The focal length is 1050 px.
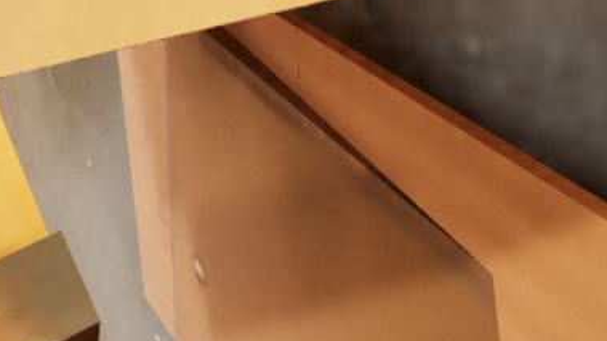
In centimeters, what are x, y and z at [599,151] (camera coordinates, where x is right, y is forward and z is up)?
(4.3, 14.9, 0.3)

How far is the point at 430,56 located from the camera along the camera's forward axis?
184 millimetres

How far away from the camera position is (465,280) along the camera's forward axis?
150 mm

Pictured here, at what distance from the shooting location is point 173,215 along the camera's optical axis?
0.26m

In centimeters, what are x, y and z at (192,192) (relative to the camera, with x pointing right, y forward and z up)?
(-2.5, 24.6, -0.5)

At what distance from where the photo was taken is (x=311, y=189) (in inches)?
7.45

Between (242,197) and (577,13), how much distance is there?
0.303 ft

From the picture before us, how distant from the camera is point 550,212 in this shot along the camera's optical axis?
0.420 feet

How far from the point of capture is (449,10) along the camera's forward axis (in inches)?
6.93

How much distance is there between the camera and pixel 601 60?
14.5 centimetres

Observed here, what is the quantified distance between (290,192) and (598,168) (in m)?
0.07

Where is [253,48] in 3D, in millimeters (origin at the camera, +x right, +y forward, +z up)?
(-10, 208, 24)

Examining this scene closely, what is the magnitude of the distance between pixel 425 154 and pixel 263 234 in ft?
0.22

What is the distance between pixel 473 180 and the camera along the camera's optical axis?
5.63 inches

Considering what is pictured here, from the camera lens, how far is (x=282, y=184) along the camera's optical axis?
20.0 centimetres

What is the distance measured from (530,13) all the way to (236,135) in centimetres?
7.7
